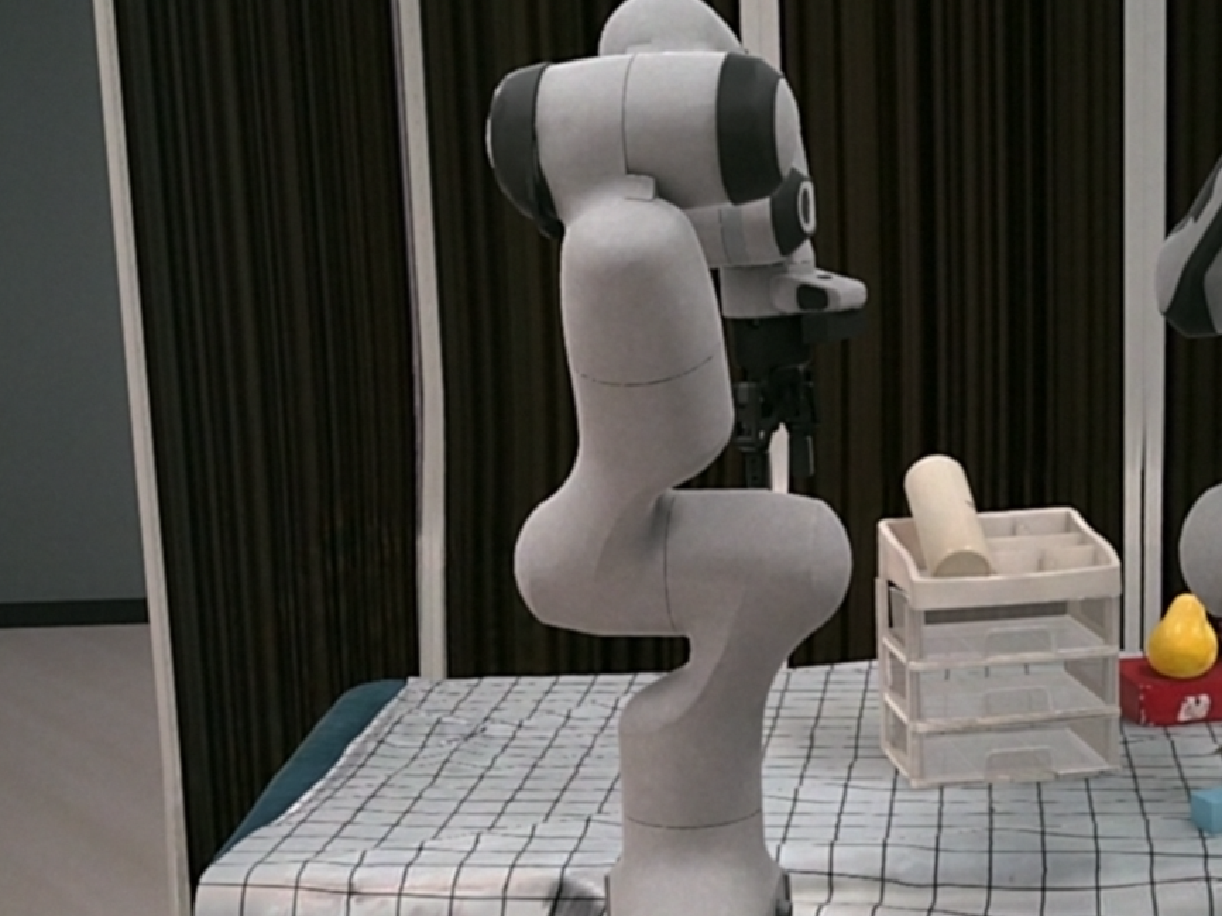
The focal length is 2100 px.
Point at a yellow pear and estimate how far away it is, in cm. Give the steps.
Position in the image: (1187, 634)
Edges: (1164, 674), (1205, 615)
Apparent size = √((1205 − 1164)² + (674 − 615)²) = 72 px
Real size ≈ 7.8 cm
Depth = focal length × real size / apparent size = 2100 × 7.8 / 72 = 227.5 cm
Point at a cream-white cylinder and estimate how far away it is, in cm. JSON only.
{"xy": [936, 522], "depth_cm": 210.3}
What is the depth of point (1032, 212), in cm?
269.3
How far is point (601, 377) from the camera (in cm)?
144.9
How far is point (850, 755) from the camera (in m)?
2.23
